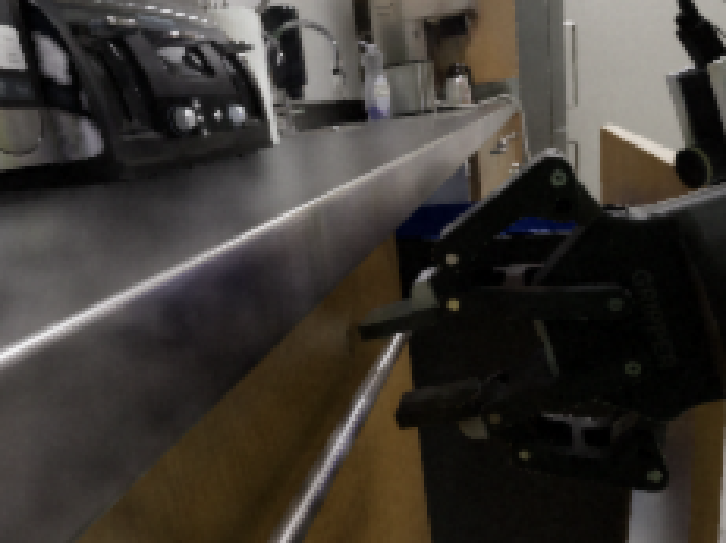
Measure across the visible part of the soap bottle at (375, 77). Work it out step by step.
True size ≈ 26.2 cm
Opposite edges: (372, 44), (379, 121)
Size in the image = sqrt((379 - 372)^2 + (121 - 44)^2) = 77 px
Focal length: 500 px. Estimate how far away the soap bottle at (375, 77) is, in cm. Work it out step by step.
Distance from the camera = focal length * true size / size in the image = 500 * 26.2 / 77 = 170.1 cm
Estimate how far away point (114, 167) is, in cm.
38.6
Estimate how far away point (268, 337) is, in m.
0.147
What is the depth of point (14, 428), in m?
0.076
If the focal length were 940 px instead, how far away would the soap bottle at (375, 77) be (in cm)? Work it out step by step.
Distance from the camera = focal length * true size / size in the image = 940 * 26.2 / 77 = 319.8 cm
